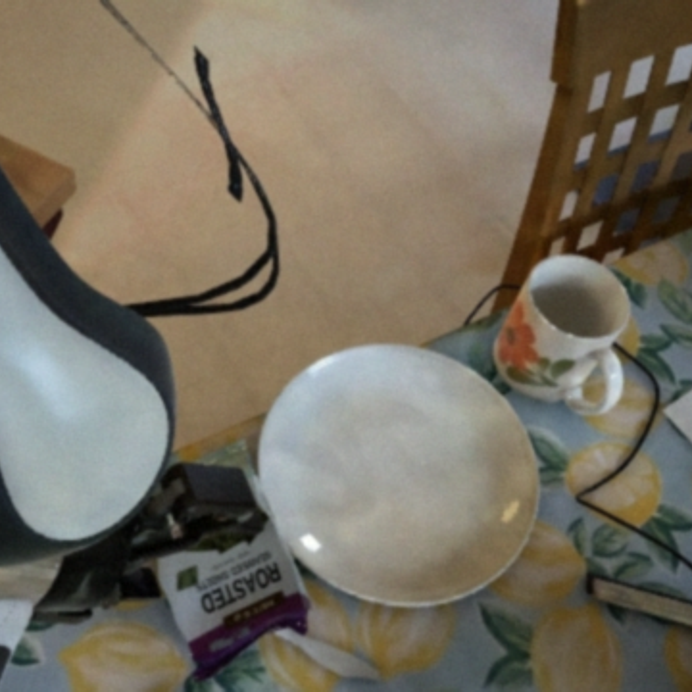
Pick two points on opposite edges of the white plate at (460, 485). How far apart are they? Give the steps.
Actual span ~ 21.6 cm
Edges: (343, 350), (457, 599)
Span in pixels = sqrt((457 - 343)**2 + (599 - 350)**2) = 274 px
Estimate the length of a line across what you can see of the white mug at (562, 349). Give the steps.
Actual span ~ 12.3 cm
Edges: (547, 401), (591, 259)
Span in pixels = sqrt((591 - 547)**2 + (401 - 259)**2) = 149 px
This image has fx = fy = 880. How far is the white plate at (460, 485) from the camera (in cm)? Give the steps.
Depth = focal length * actual span / span in pixels = 880 * 21.6 / 274 = 69.4 cm
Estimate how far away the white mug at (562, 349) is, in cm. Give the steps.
Depth = focal length * actual span / span in pixels = 880 * 12.3 / 149 = 72.6 cm
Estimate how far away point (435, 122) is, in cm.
204.3
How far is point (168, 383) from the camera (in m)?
0.312
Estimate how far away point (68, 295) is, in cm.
27.1
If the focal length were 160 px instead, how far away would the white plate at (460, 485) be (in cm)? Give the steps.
Depth = focal length * actual span / span in pixels = 160 * 21.6 / 274 = 12.6 cm
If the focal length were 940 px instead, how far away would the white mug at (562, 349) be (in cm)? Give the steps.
Depth = focal length * actual span / span in pixels = 940 * 12.3 / 149 = 77.6 cm
